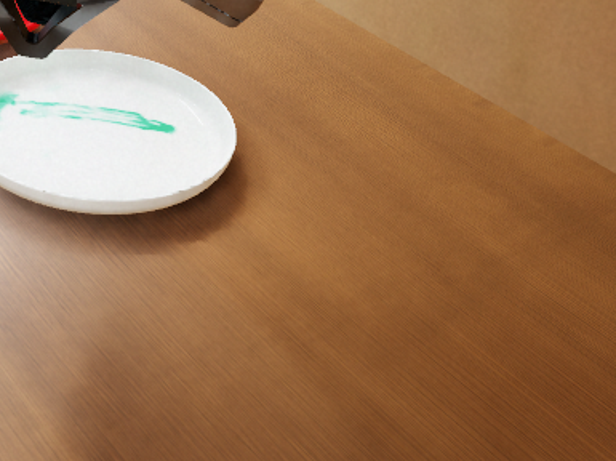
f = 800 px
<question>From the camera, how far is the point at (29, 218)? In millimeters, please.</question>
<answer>461</answer>
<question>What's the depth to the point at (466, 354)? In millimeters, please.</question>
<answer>463</answer>
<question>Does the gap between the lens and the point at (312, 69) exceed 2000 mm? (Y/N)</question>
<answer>N</answer>
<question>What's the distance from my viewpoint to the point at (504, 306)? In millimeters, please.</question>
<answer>504</answer>
